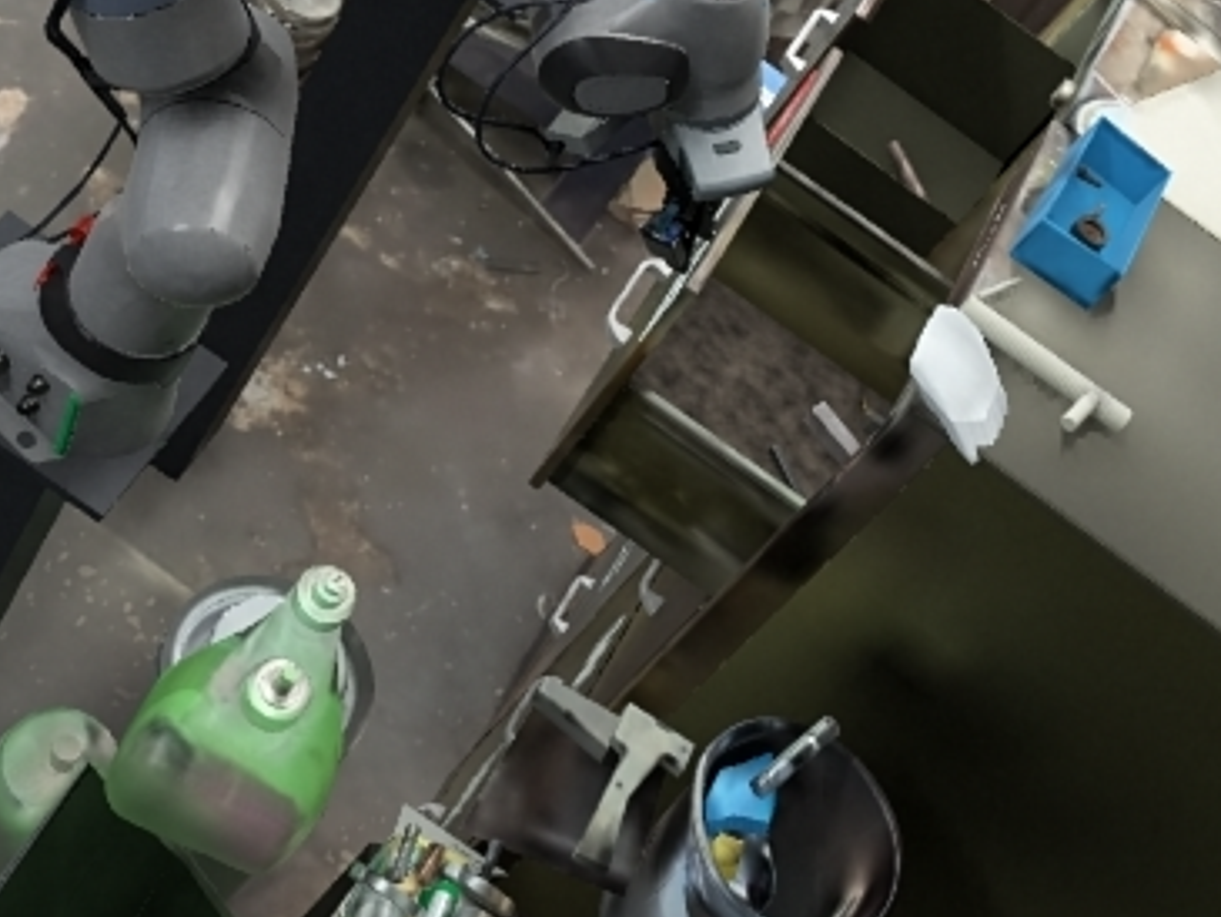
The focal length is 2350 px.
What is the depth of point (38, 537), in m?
2.136
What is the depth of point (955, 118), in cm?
271.1
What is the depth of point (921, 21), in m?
2.654
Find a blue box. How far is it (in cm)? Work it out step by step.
Pixel: (1125, 182)
Opposite edges: (1047, 185), (1140, 239)
Apparent size = √((1140 - 1047)² + (239 - 185)²) = 108 px
Actual size ≈ 9.2 cm
Distance = focal length · actual size / apparent size = 2350 · 9.2 / 108 = 200.2 cm
